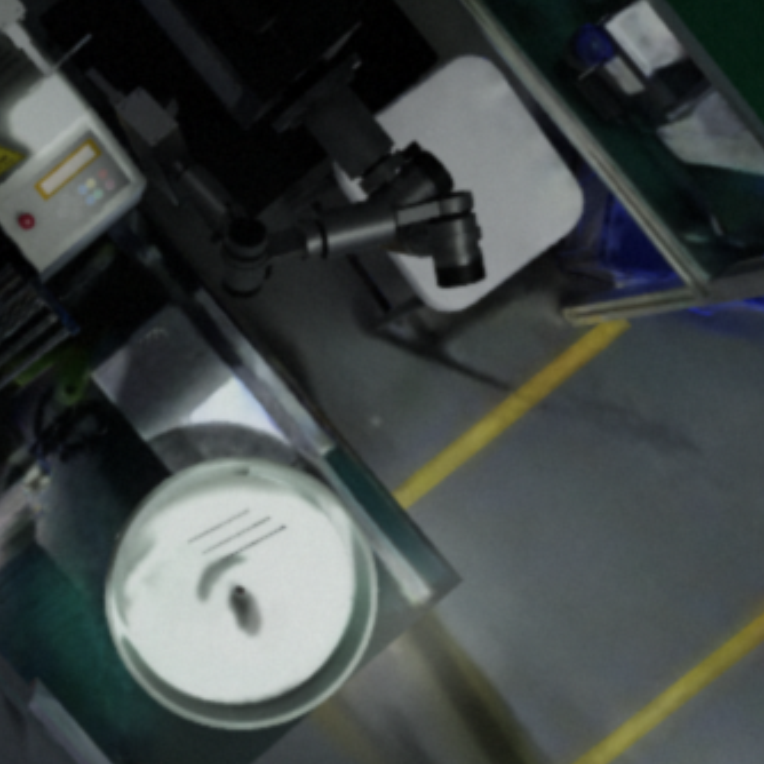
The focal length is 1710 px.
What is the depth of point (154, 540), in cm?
254.7
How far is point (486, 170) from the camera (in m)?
2.694
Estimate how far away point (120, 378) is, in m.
2.566
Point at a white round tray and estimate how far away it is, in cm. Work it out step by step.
Pixel: (188, 611)
Endpoints: (105, 592), (376, 592)
Size in the image = 376 - 105 = 271 px
Physical size ≈ 40.1 cm
Depth = focal length × physical size / size in the image = 1710 × 40.1 / 271 = 253.0 cm
